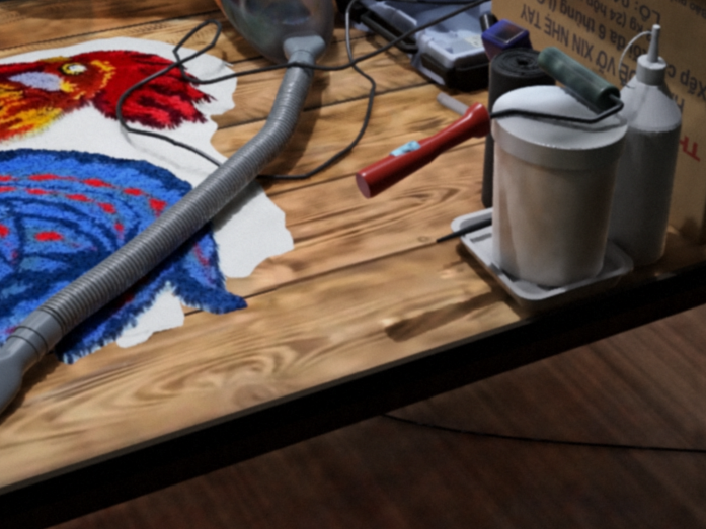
**Say the depth of the white lidded jar at [557, 231]. Answer in feet.**
3.8 feet.

**What's the z-distance of the spot at [486, 448] from the camera? Answer in feet.**
6.9 feet.

**Need to know the nearer one: the shallow tray at [481, 247] or the spot at [23, 81].**
The shallow tray at [481, 247].

**How far into the scene is the purple glue gun at [517, 36], counting from the camera? Answer in feet.**
4.2 feet.

